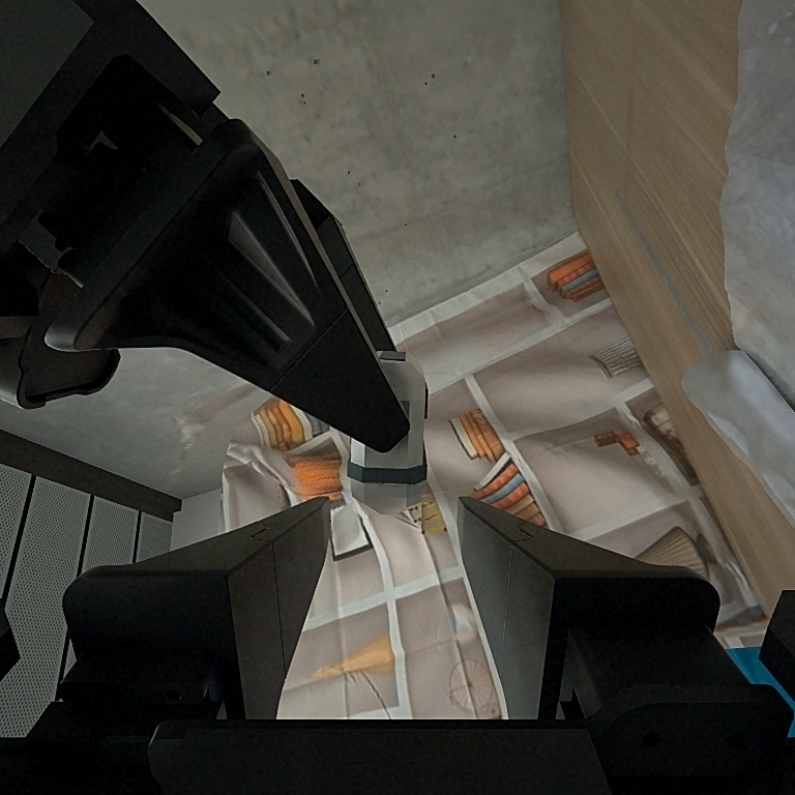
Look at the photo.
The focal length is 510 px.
Horizontal and vertical move so the jaws point at the spot at x=328, y=247? Roughly is fine. Say it as you would aloud. Left three centimetres; up eight centimetres.
to reach the spot at x=740, y=230 the gripper should move how much each direction in its frame
Roughly is fine. Say it as you would aloud. Right twenty-five centimetres; up eight centimetres; forward twenty-four centimetres.
how far r the fingers from the spot at x=732, y=392
Roughly is fine. Say it as you would aloud. Forty-two centimetres.
